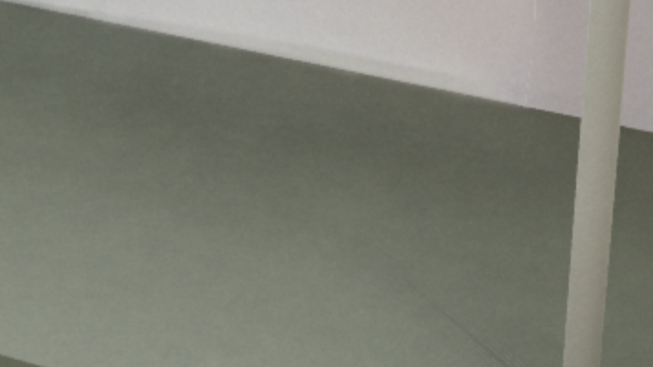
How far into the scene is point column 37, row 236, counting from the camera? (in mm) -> 1098 millimeters.
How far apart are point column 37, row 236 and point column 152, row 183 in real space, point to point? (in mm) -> 74 millimeters.
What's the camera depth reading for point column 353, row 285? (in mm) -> 1063 millimeters.
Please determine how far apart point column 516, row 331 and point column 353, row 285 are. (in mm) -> 85 millimeters.
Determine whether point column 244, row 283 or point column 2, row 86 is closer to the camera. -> Point column 244, row 283.
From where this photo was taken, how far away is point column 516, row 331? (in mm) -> 1032 millimeters.
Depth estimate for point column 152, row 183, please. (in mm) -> 1140 millimeters.
